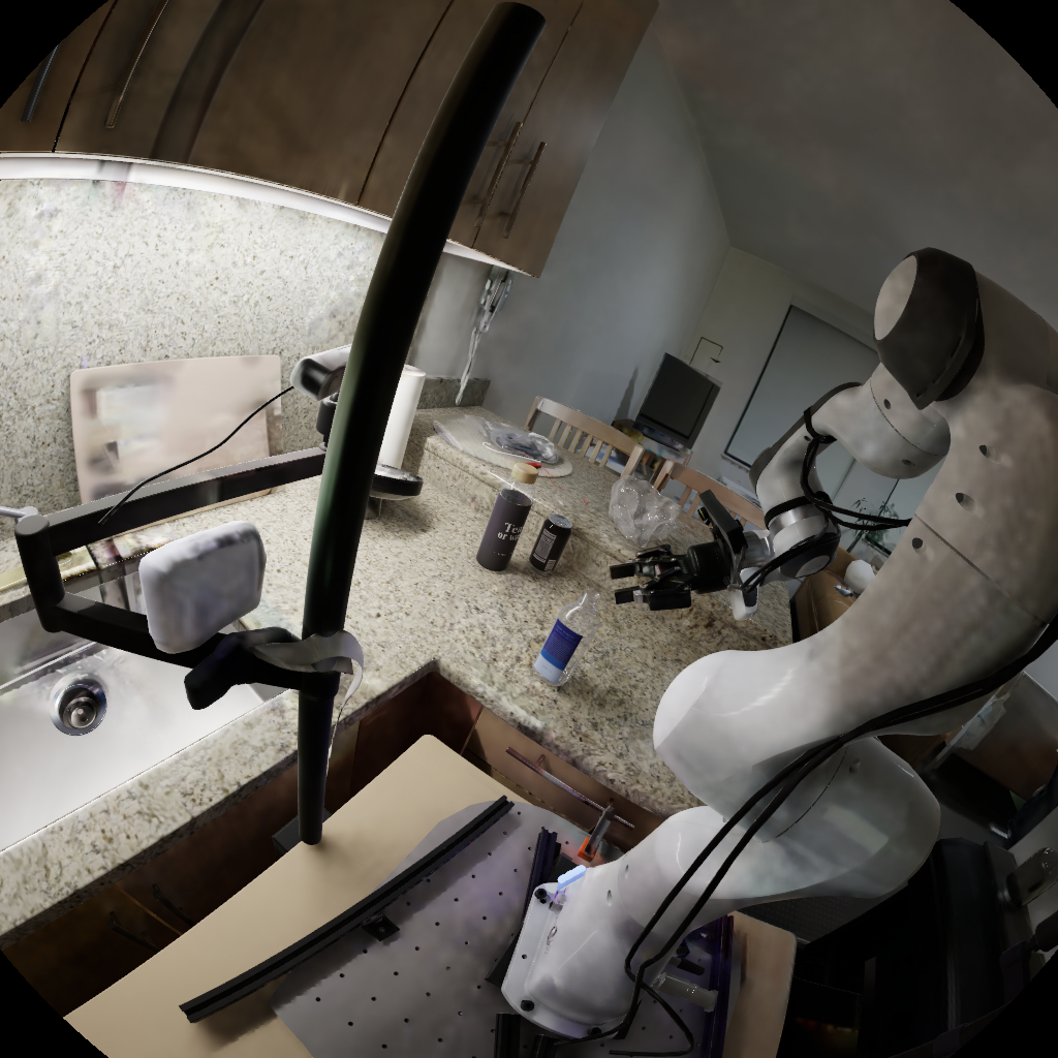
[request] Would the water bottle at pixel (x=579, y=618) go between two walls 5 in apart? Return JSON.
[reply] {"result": true}
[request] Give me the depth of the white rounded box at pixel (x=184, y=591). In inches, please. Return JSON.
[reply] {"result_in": 9}
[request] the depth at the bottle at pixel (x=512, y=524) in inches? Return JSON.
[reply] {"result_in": 36}
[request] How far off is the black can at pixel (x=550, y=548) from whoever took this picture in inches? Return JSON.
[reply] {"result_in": 39}
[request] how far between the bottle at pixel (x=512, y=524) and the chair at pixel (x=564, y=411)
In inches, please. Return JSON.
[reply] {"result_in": 37}
